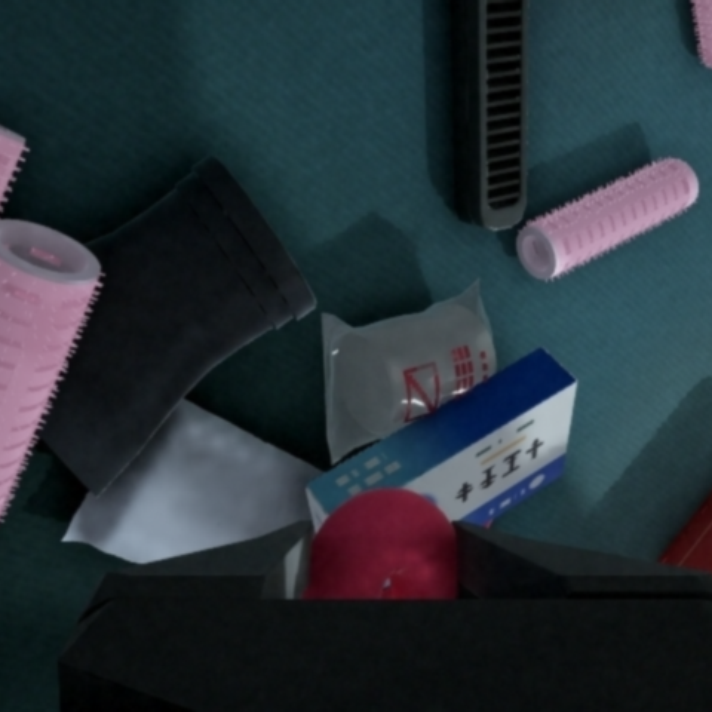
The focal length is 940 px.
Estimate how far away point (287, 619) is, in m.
0.10
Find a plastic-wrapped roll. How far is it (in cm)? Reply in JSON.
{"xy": [376, 365], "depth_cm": 28.7}
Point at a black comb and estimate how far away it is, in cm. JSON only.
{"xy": [503, 199], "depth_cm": 31.6}
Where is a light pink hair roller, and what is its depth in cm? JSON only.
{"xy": [543, 238], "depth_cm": 33.0}
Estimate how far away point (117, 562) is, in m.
0.29
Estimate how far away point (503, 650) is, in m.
0.09
